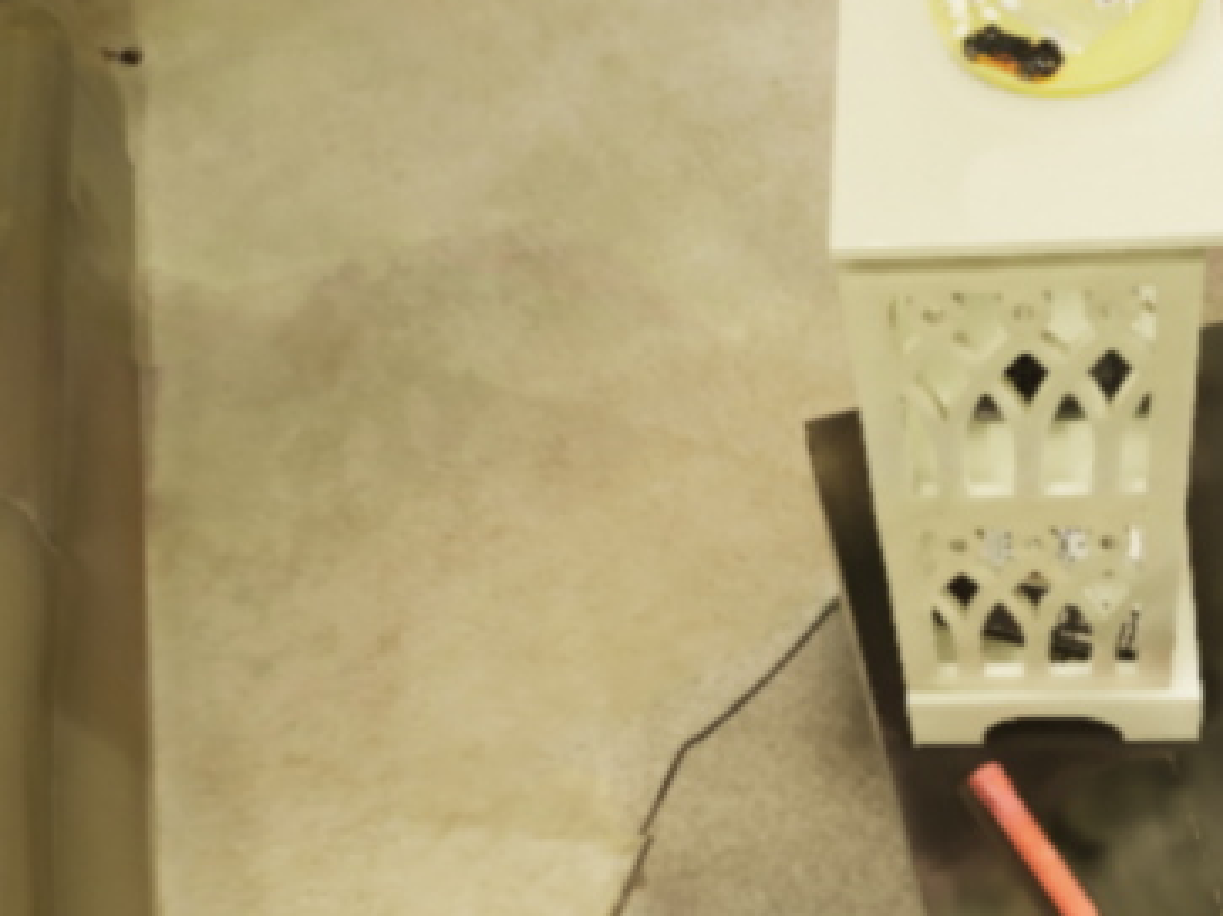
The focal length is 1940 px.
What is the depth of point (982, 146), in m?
1.25
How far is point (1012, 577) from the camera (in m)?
1.57
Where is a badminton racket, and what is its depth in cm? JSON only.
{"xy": [988, 779], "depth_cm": 174.5}
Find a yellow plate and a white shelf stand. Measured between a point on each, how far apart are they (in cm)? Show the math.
Yellow plate: pixel (1133, 62), depth ≈ 127.9 cm
White shelf stand: pixel (1005, 250), depth ≈ 121.3 cm
Offset in the image plane ≈ 15.7 cm
Depth offset = 127.9 − 121.3 = 6.6 cm
Distance = √(offset in the image plane² + depth offset²) = √(15.7² + 6.6²) = 17.0 cm
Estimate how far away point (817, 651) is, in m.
2.31
